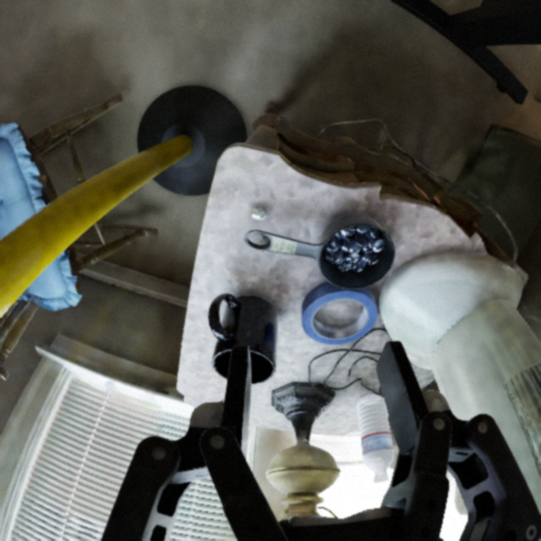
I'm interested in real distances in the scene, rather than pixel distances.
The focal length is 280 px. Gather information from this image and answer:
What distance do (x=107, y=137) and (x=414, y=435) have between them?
3.398ft

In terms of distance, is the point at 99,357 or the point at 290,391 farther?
the point at 99,357

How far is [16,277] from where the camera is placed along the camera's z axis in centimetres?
19.3

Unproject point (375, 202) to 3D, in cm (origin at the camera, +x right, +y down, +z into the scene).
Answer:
(11.8, -7.7, 29.4)

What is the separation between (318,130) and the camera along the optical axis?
0.737m

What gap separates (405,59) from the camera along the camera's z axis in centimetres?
57.6

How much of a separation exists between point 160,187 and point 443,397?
95.3 cm

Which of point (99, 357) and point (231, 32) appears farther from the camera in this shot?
point (99, 357)

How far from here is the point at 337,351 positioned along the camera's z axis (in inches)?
17.53

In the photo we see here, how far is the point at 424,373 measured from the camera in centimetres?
49.4

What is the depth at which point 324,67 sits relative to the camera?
24.51 inches

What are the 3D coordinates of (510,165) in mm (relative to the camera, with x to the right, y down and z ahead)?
(687, -300, 552)

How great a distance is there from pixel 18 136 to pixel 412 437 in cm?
69.4

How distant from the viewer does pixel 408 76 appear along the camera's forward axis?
0.606m

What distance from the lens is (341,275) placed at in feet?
1.099

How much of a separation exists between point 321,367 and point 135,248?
0.866m

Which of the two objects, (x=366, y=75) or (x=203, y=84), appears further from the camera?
(x=203, y=84)
